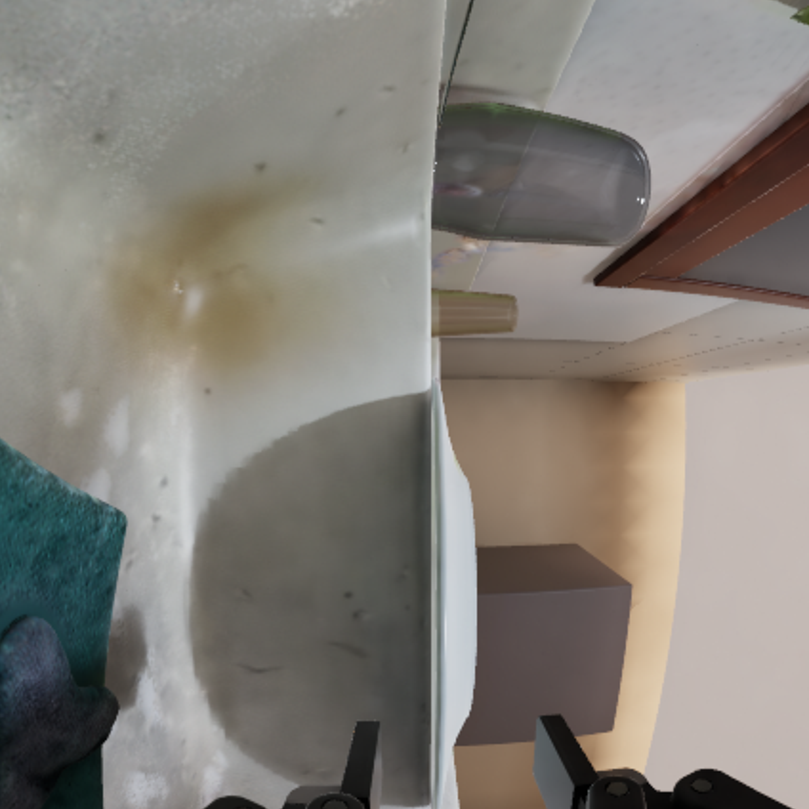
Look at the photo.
[request] camera view, up or down, to get the fingers pointed at the transparent grey container
[reply] Up.
[request] sideways offset the transparent grey container vs gripper
[reply] 3.6 cm to the right.
[request] What's the fingertip-to-target distance if the target is pixel (159,712)?
[reply] 10.9 cm.
